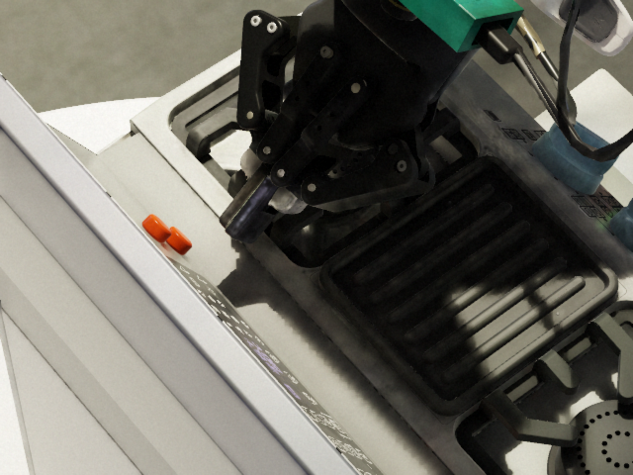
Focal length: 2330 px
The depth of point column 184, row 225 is 118.8 cm.
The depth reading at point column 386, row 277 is 117.2 cm.
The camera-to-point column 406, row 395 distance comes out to 114.1 cm.
